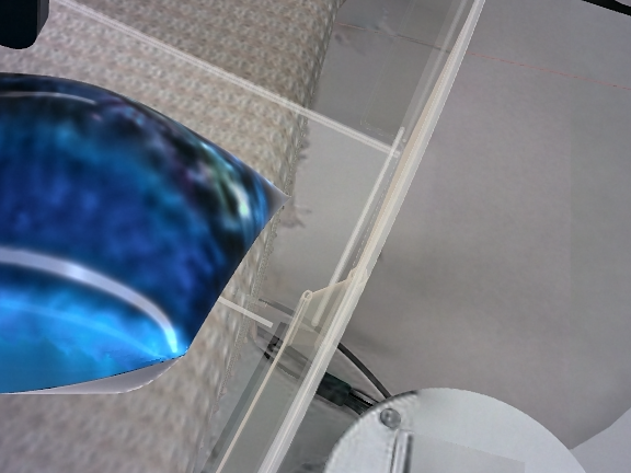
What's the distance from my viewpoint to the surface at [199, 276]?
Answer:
roughly 16.4 centimeters
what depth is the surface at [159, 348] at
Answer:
roughly 15.8 centimeters
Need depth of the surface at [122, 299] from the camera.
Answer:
roughly 15.7 centimeters
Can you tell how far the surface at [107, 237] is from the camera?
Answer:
roughly 16.0 centimeters
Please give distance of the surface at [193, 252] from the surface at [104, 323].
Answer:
roughly 1.9 centimeters
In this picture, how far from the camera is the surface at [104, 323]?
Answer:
roughly 15.7 centimeters
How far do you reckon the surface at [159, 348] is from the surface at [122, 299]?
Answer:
roughly 1.0 centimeters
